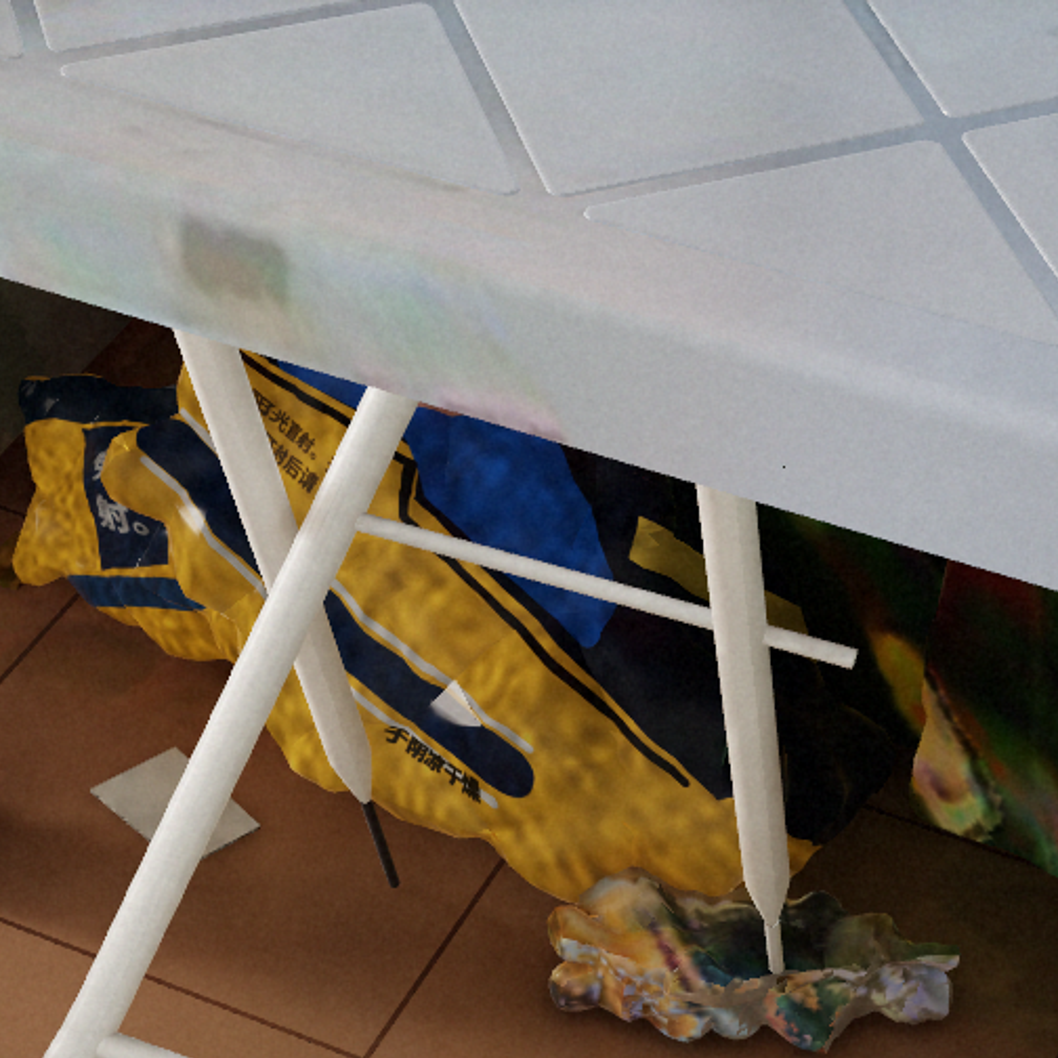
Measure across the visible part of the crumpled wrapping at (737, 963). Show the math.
True span ≈ 20.1 cm
Edge pixels: (550, 939), (952, 992)
Span in the image = √((952 - 550)² + (992 - 939)²) = 405 px
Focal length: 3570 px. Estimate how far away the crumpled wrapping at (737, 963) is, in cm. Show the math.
Distance = focal length × true span / span in the image = 3570 × 20.1 / 405 = 177.2 cm
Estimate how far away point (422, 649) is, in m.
1.76
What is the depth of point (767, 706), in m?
1.46
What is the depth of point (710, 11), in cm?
93.2
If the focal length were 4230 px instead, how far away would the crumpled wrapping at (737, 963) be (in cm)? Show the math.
Distance = focal length × true span / span in the image = 4230 × 20.1 / 405 = 209.9 cm
